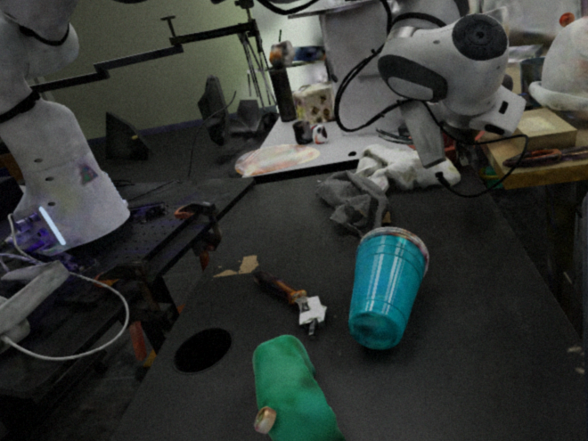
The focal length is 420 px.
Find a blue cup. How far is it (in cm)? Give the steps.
Location: (379, 297)
Edges: (382, 349), (395, 227)
Span in the image = √((395 - 382)² + (349 - 227)²) = 123 px
Physical span ≈ 14.6 cm
Depth = focal length · physical span / span in the image = 420 · 14.6 / 123 = 49.9 cm
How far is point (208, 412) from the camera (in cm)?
44.7
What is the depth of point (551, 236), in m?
1.14
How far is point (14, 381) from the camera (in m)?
0.53
